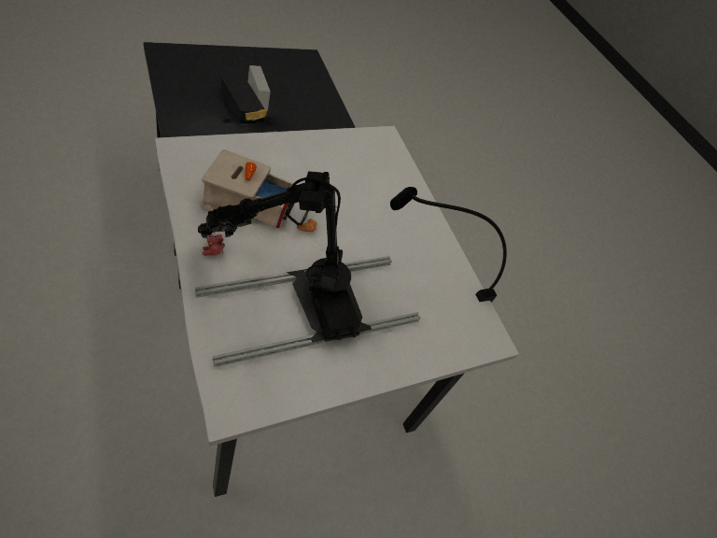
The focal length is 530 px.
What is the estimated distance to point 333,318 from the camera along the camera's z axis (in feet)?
4.515

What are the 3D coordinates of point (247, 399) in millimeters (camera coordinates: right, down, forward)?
(-262, 309, 1261)

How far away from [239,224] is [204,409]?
439 millimetres

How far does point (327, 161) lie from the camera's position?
1.855 meters

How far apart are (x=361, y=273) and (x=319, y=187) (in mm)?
445

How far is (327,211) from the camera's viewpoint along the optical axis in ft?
4.074

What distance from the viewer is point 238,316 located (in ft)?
4.567

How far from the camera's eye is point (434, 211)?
1832 millimetres

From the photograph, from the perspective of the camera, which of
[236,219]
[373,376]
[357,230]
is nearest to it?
[236,219]

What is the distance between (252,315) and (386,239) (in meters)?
0.518

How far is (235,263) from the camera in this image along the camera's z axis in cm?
149.2

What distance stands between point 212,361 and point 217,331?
0.085m

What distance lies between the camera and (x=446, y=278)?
1654 millimetres

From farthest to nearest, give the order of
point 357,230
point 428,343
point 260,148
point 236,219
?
point 260,148 → point 357,230 → point 428,343 → point 236,219

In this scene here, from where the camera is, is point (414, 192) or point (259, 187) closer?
point (414, 192)

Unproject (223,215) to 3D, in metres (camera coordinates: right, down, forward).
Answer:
(-0.329, -0.131, 1.296)

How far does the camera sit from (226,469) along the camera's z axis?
1580 mm

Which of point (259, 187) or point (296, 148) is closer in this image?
point (259, 187)

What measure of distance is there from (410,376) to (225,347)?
1.589ft

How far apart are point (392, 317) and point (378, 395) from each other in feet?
0.805

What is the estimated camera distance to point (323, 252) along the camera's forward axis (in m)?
1.596

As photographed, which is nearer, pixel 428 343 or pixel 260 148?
pixel 428 343

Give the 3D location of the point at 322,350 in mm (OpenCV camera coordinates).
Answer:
(-94, 214, 1391)
